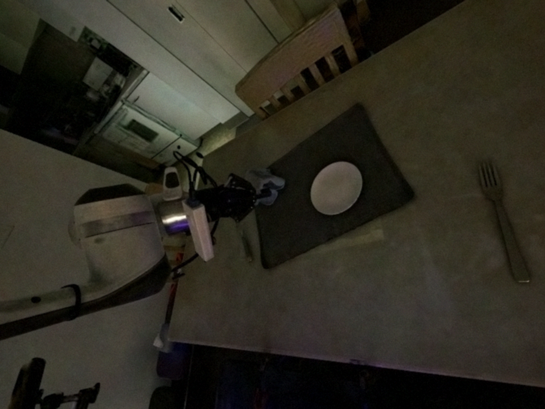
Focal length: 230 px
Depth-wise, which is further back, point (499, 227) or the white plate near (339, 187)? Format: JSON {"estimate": "white plate near (339, 187)"}
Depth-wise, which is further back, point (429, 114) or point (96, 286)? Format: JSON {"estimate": "point (429, 114)"}
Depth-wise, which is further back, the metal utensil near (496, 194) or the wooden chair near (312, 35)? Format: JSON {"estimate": "wooden chair"}
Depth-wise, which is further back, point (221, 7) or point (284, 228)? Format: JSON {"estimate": "point (221, 7)"}
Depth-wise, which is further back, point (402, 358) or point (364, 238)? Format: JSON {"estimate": "point (364, 238)"}
